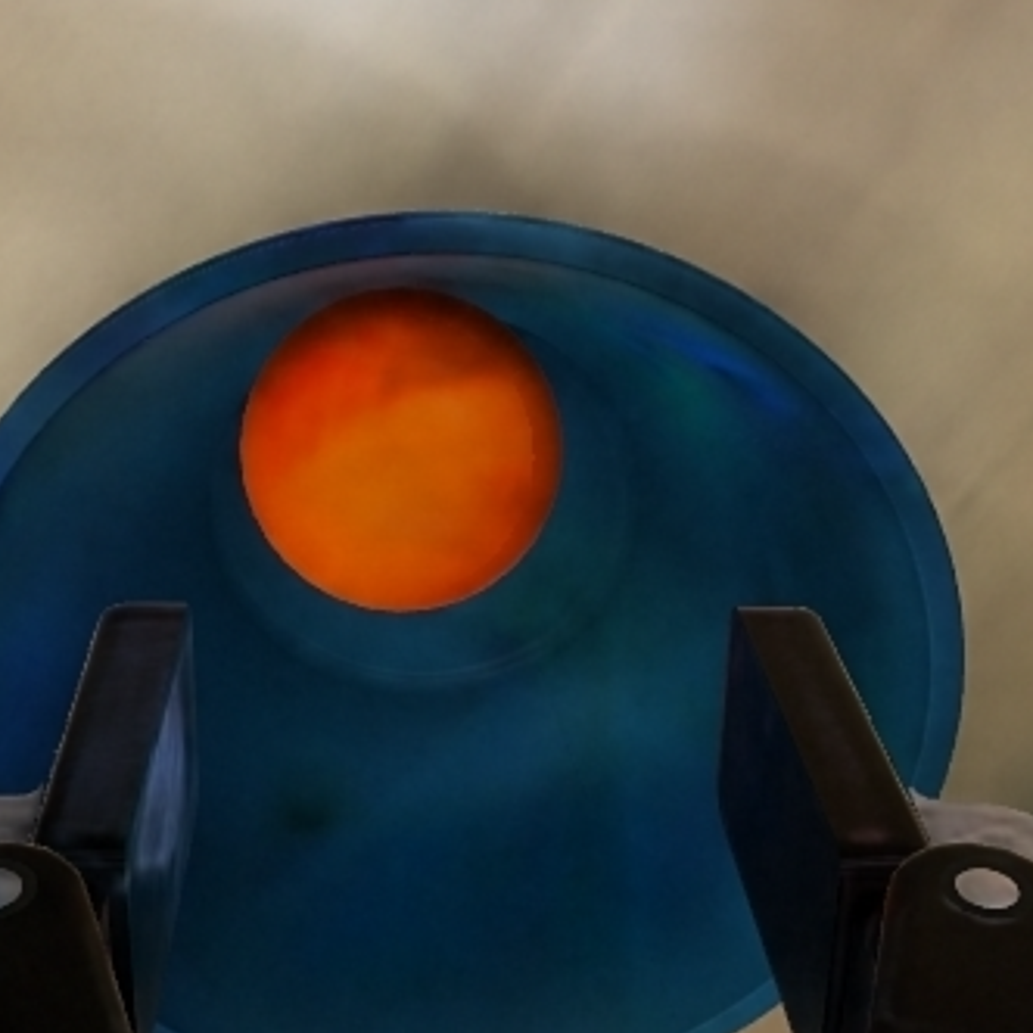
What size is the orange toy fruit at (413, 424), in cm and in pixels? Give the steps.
Actual size ≈ 3.7 cm
Edge pixels: (329, 594), (473, 305)
Size in the image = √((473 - 329)² + (594 - 305)²) = 323 px
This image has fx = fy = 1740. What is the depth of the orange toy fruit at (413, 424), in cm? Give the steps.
Depth = focal length × actual size / size in the image = 1740 × 3.7 / 323 = 19.9 cm
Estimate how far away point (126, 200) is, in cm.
23.4
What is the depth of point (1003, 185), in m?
0.233
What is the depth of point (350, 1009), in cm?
22.8
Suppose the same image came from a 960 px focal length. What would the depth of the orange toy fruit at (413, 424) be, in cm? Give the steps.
Depth = focal length × actual size / size in the image = 960 × 3.7 / 323 = 11.0 cm
